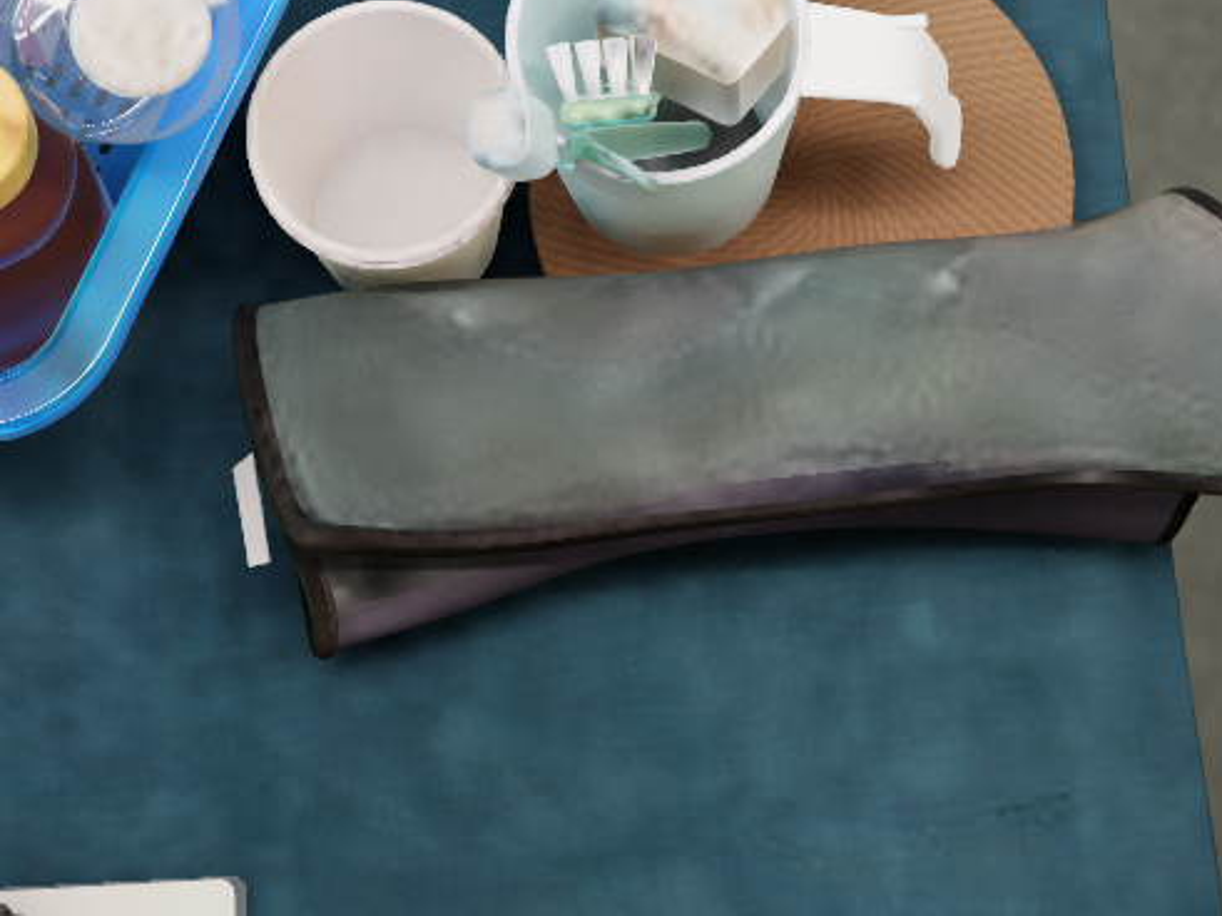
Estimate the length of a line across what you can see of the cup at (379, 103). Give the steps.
Real span ≈ 7.3 cm
Edge pixels: (379, 0), (379, 261)
Span in the image = 261 - 0 = 261 px
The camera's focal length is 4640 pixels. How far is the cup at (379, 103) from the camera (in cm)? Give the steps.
Depth = focal length * real span / span in the image = 4640 * 7.3 / 261 = 129.8 cm
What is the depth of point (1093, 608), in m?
1.28
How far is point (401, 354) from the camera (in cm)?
123.7
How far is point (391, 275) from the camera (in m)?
1.25
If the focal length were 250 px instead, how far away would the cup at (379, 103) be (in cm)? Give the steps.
Depth = focal length * real span / span in the image = 250 * 7.3 / 261 = 7.0 cm
